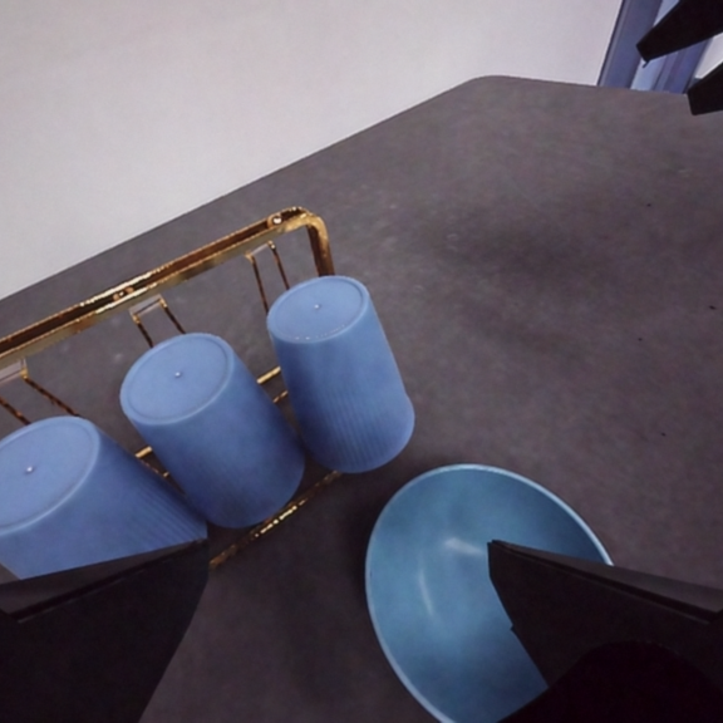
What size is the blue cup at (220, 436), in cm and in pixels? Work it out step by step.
True span ≈ 12.6 cm
Endpoints: (153, 347), (277, 512)
Apparent span = √((277 − 153)² + (512 − 347)²) = 206 px
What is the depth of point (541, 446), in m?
0.278
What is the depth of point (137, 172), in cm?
56.9
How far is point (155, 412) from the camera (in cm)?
16.8
